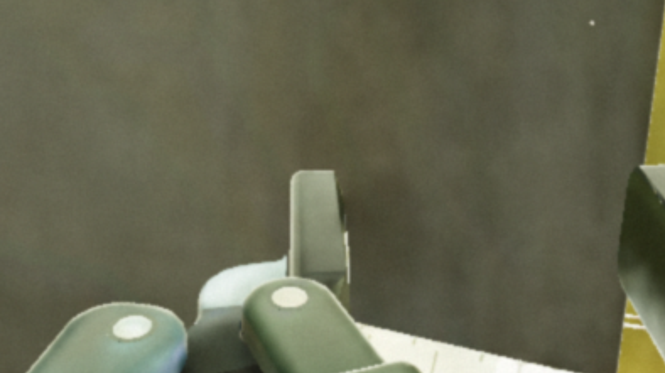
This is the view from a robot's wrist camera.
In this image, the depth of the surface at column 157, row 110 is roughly 30.9 cm.
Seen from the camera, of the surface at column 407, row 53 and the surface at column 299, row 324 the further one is the surface at column 407, row 53.
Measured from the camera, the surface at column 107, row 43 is 30.1 cm away.
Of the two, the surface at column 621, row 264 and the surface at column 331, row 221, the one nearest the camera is the surface at column 331, row 221.
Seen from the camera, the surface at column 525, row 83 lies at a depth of 38.6 cm.
